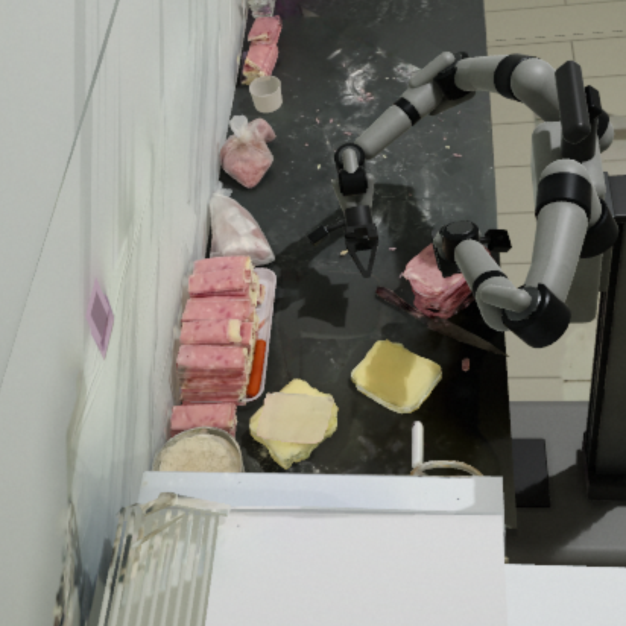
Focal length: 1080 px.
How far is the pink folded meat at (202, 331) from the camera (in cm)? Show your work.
Real span ~ 12.2 cm
Edges: (180, 331), (240, 331)
Span in the image = 240 - 180 = 60 px
Distance = focal length * real span / span in the image = 1080 * 12.2 / 60 = 219.6 cm
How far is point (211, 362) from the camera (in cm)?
216.0
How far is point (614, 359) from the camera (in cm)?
230.0
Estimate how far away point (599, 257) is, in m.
2.023
